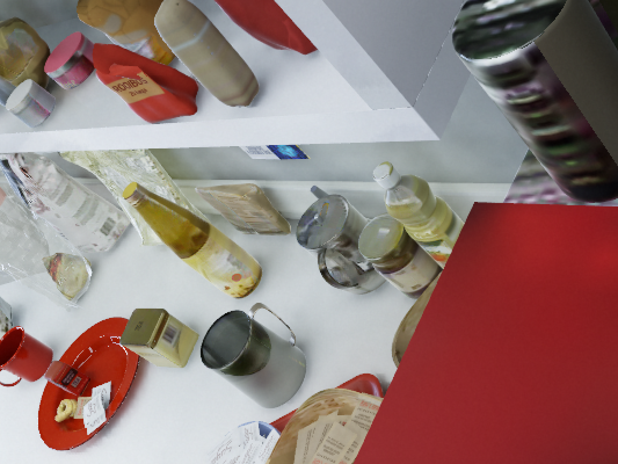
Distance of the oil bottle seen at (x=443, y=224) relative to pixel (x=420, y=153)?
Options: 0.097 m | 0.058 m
0.097 m
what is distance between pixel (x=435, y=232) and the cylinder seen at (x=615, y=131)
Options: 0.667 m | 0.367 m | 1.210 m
0.667 m
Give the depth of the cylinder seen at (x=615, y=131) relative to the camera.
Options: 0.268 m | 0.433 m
0.433 m
